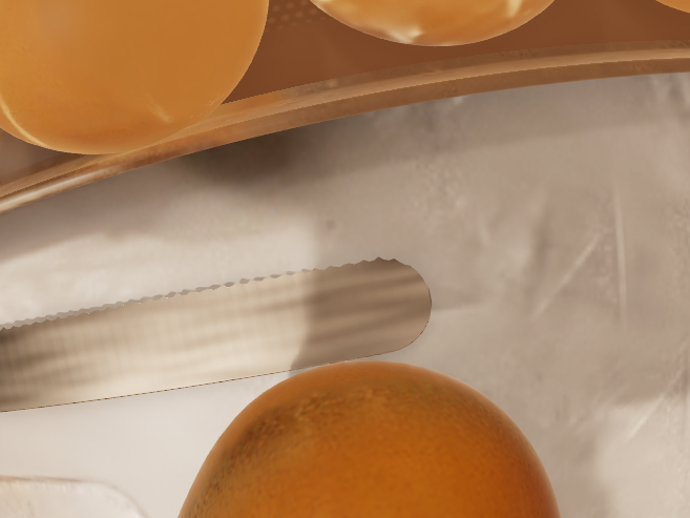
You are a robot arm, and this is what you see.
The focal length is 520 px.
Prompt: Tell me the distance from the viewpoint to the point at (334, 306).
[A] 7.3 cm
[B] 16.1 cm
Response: B

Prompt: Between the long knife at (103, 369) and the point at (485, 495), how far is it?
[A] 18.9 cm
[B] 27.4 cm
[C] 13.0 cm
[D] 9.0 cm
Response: C

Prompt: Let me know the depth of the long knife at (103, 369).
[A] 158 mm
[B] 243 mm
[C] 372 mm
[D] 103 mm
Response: A

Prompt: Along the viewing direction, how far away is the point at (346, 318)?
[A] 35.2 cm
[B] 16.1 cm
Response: B

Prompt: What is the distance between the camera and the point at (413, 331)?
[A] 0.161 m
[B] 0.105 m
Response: A

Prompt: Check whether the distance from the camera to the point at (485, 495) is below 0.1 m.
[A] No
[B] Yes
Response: B

